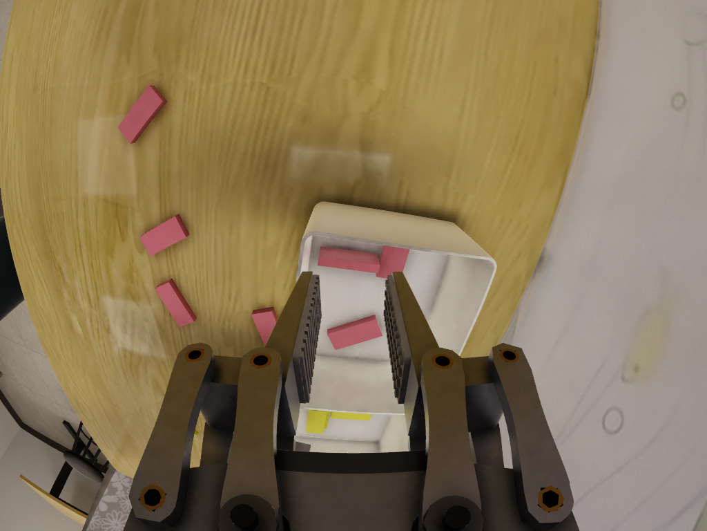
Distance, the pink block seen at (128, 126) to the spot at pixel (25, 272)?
That's roughly 0.277 m.

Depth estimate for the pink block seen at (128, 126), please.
Depth: 0.183 m.

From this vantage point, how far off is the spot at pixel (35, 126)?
0.170 m from the camera.

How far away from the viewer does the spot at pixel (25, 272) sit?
0.237 m or so.

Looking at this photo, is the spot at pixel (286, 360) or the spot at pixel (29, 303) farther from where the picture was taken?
The more distant is the spot at pixel (29, 303).

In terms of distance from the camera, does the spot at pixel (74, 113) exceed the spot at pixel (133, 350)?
No

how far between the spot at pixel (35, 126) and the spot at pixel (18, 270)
Somewhere around 0.199 m.

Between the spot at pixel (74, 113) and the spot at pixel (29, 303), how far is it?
About 0.284 m apart.

